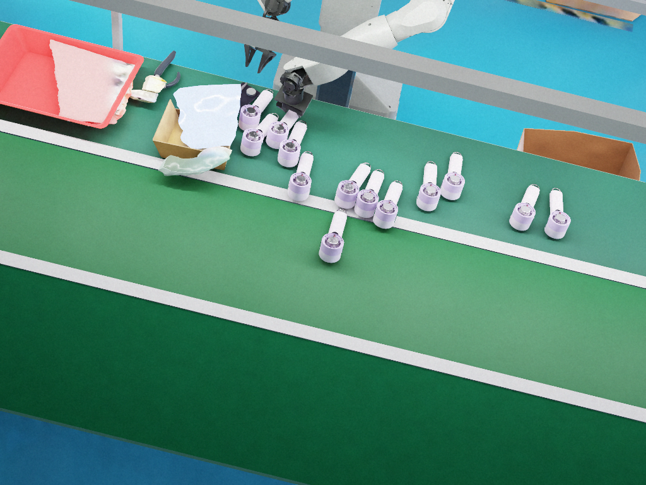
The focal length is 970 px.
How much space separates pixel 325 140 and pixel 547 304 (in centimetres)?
85.3

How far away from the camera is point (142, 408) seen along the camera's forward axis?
2.446 meters

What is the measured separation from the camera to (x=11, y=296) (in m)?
2.584

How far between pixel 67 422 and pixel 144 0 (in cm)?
112.0

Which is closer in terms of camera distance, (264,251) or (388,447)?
(388,447)

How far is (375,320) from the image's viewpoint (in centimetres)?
268.6

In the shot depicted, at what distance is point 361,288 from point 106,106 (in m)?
0.963

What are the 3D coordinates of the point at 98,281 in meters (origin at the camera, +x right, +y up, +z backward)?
(-0.614, -0.108, -2.639)

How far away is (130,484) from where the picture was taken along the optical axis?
3073 mm

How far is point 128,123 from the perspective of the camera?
117.63 inches

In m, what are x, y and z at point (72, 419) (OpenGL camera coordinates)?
(-0.623, -0.439, -2.405)

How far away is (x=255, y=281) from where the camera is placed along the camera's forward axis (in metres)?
2.709

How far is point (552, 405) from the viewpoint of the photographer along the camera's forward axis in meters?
2.603

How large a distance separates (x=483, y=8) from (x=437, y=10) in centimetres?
202.0

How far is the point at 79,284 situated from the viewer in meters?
2.632

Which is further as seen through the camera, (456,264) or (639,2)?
(456,264)

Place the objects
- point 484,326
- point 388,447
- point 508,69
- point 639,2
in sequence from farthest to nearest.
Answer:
point 508,69 > point 484,326 > point 388,447 > point 639,2
